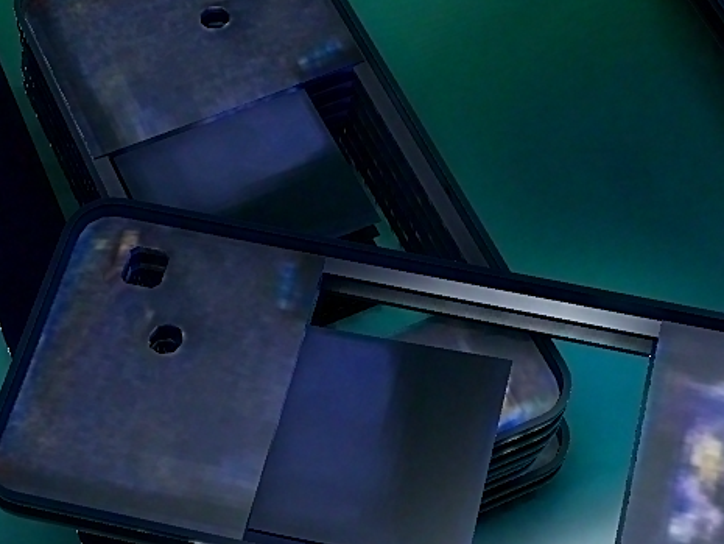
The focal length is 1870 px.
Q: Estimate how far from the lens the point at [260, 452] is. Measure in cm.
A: 36.9
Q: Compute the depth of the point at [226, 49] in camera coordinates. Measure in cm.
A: 44.4
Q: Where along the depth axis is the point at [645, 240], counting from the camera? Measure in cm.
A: 47.4
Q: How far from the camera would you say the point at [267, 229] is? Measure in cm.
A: 39.4
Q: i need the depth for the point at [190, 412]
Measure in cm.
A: 37.4
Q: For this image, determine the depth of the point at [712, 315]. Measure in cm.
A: 38.2
